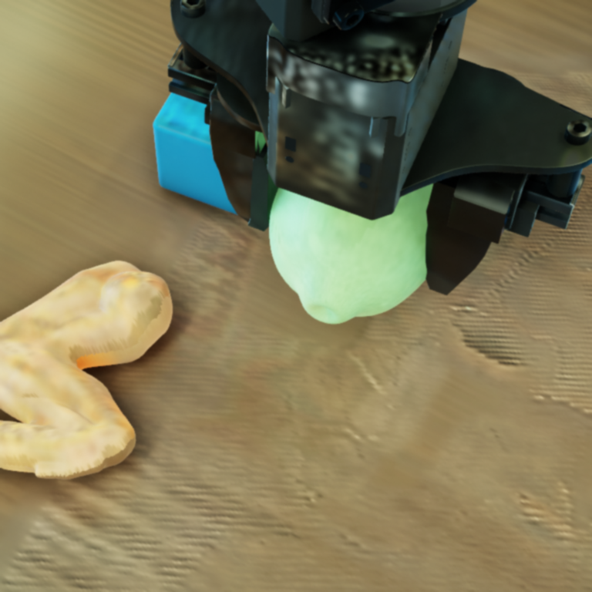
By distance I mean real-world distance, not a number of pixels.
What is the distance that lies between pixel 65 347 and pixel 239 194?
6.4 cm

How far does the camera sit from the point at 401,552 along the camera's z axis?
395 mm

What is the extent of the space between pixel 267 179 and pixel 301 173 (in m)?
0.048

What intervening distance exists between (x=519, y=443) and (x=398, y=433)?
3.2 centimetres

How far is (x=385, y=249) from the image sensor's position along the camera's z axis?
1.212 feet

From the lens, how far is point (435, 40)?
0.310 metres

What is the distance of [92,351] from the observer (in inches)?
16.15

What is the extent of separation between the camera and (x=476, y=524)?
0.399 metres

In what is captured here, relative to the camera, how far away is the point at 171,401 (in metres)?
0.417

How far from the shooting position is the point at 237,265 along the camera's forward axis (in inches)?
17.30

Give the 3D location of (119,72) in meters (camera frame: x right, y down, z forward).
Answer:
(-0.053, -0.068, 0.476)

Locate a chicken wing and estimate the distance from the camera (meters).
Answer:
(79, 320), 0.411 meters

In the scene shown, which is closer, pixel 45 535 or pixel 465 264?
pixel 465 264

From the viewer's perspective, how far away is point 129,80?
18.66 inches

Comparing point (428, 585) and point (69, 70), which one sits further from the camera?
point (69, 70)

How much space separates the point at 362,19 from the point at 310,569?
0.502ft

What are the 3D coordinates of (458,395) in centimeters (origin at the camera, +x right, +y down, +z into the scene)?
(4.3, 2.6, 41.9)

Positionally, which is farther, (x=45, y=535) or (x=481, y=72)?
(x=45, y=535)
